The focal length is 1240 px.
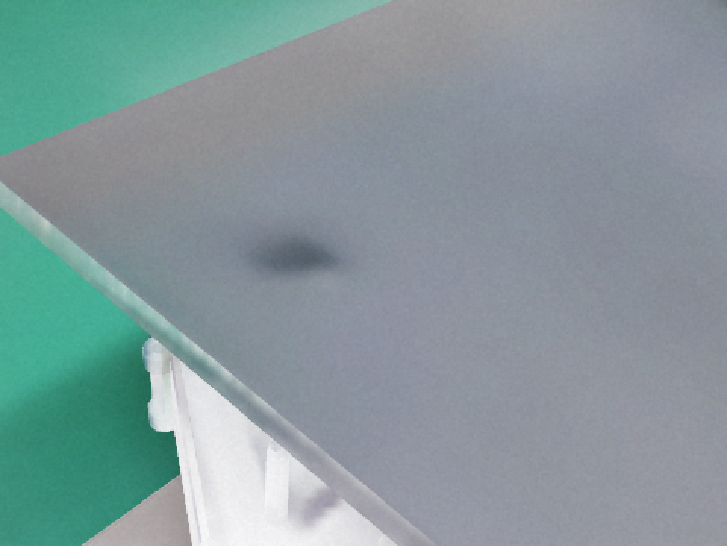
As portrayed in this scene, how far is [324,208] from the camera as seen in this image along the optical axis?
183 mm

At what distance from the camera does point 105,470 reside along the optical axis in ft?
0.745

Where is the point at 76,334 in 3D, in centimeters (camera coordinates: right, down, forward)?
(-5.8, 1.2, 25.0)

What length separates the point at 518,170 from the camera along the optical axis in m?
0.193

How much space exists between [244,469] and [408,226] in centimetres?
4.3

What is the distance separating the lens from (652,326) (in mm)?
171

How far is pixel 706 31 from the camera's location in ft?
0.750

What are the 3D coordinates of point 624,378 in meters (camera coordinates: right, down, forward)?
(0.034, 0.014, 0.163)

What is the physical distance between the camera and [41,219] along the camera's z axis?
17.6cm

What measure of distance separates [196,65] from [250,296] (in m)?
0.162

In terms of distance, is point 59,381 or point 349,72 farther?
point 59,381

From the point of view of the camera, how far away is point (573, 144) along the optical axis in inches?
7.86

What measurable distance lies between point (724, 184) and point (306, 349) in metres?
0.076

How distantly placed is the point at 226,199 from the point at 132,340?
7.7 cm

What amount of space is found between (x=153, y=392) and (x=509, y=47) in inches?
3.37

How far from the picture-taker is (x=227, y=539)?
175 mm

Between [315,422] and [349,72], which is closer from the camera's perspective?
[315,422]

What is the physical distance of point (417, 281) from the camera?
0.173 m

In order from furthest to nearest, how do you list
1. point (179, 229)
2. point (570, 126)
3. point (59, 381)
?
1. point (59, 381)
2. point (570, 126)
3. point (179, 229)

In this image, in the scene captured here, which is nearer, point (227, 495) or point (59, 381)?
point (227, 495)

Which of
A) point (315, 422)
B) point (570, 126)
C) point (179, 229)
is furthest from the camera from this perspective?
point (570, 126)

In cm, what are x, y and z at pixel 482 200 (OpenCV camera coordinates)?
(1.8, -1.1, 18.7)

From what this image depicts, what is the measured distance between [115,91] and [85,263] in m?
0.143
